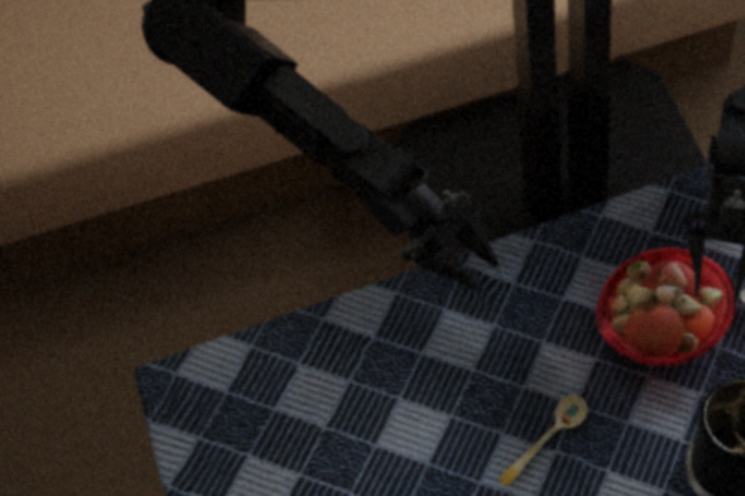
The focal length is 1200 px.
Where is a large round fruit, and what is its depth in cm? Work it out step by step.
Position in the image: (644, 323)
Opposite edges: (625, 330), (683, 330)
Size in pixels = 683 - 625 = 58 px
True size: about 7.8 cm
Depth = focal length * true size / size in pixels = 1200 * 7.8 / 58 = 161.4 cm
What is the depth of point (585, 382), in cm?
166.3
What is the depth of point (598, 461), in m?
1.608
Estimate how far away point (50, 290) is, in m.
2.640
